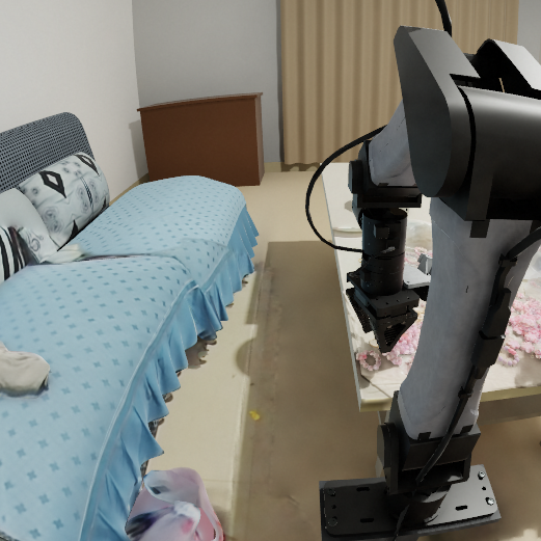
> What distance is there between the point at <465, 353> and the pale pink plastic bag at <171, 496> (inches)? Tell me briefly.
About 26.9 in, straight-line.
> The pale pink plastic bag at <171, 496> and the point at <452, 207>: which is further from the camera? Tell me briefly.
The pale pink plastic bag at <171, 496> is farther.
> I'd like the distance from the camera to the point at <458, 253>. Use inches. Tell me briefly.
Looks like 7.4 in.
